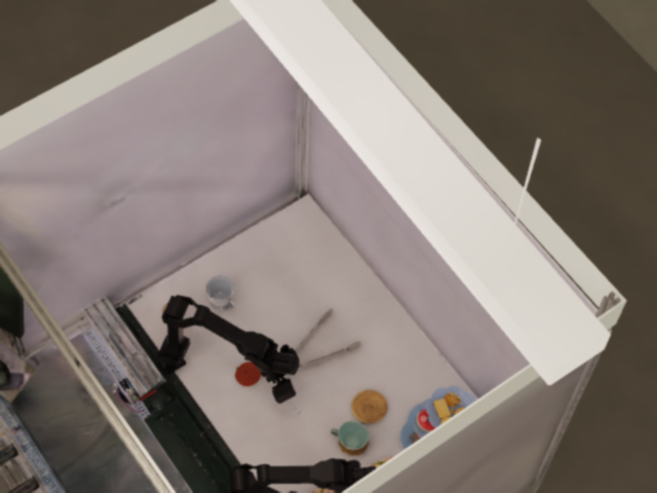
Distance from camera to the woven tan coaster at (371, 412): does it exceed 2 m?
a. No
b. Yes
b
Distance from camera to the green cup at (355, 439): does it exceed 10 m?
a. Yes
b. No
b
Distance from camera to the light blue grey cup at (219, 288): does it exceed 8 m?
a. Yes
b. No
b
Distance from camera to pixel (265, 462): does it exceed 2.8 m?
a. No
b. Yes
b
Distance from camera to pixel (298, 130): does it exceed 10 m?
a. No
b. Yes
a
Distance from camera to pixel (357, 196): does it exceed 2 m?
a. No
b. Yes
b
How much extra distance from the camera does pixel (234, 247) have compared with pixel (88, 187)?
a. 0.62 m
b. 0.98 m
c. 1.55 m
a
